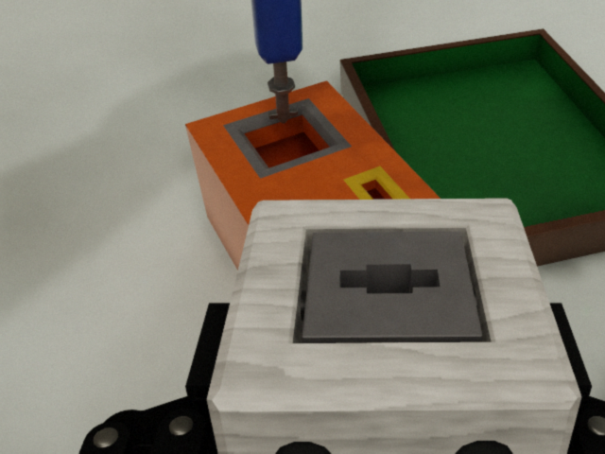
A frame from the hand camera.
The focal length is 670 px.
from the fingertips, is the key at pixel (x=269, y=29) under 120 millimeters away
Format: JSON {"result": false}
